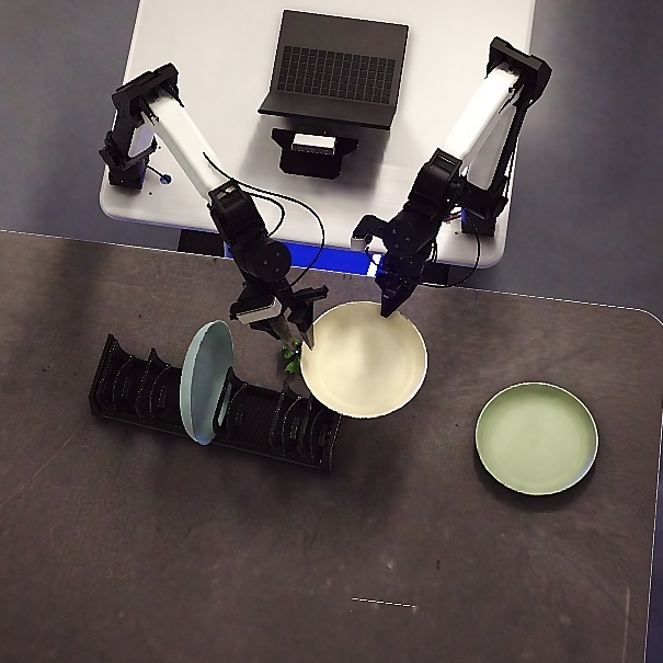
I'd like to know the distance between the black plate rack at <309, 421> and the beige plate at <373, 379>. [feet] Just the number.
Answer:
0.6
Camera-to-green plate at <532, 427> range? [feet] Just the number.
Answer:
13.0
how far the green plate at <532, 427> from the laptop at <353, 70>
[feet] Just the number.
Answer:
2.4
What's the distance from my viewpoint to the laptop at <353, 70>? [feet] Just the number.
Answer:
13.9
Not the pixel distance, the real one: how far is the surface at <221, 209> from the surface at <641, 130>? [feet] Just the number.
Answer:
5.4
